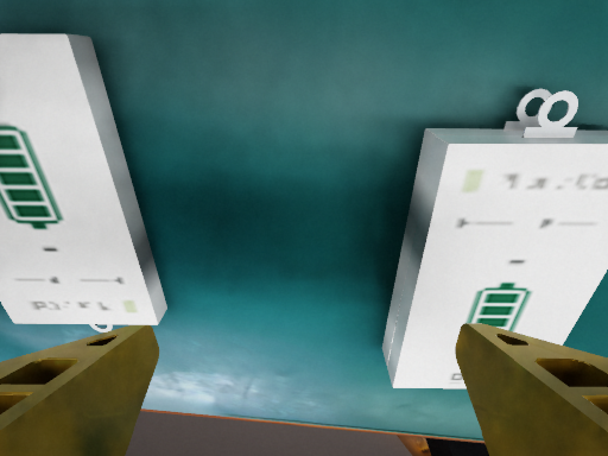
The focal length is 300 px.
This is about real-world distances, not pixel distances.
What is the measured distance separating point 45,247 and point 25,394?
104 millimetres

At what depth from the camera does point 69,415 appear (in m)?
0.06

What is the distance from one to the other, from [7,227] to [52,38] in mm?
86

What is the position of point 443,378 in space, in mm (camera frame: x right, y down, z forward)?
(74, 79, 160)

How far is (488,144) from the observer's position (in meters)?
0.10

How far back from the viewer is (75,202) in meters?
0.13

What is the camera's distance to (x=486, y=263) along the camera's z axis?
0.12 meters

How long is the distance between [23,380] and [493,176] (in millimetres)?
146

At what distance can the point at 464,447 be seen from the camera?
31.5 cm

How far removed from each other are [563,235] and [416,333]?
7.2 centimetres

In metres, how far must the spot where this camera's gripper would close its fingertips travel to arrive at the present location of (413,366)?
0.09

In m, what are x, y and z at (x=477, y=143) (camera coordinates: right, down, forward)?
(0.058, -0.028, 0.102)

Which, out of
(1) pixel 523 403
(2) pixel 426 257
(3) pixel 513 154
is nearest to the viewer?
(1) pixel 523 403

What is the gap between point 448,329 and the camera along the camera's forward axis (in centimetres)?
14.3

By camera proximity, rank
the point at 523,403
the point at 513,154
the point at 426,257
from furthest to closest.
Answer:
the point at 426,257 > the point at 513,154 > the point at 523,403

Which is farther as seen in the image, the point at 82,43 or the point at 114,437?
the point at 82,43

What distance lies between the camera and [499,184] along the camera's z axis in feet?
0.35

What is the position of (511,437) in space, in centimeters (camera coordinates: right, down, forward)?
(4.8, 4.9, 7.0)

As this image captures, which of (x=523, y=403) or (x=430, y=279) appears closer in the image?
(x=523, y=403)

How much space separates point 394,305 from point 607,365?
9.9 cm

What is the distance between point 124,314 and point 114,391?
9.3 cm

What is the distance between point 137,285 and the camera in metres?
0.15

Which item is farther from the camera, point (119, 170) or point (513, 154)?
point (119, 170)

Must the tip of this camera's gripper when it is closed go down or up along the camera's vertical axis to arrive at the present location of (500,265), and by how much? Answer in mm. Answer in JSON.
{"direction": "up", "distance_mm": 18}

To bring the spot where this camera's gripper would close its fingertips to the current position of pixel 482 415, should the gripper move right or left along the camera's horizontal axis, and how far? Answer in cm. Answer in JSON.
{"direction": "right", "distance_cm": 4.9}

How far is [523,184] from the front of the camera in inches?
4.26

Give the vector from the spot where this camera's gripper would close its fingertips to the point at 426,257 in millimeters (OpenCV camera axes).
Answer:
(50, -22, 29)
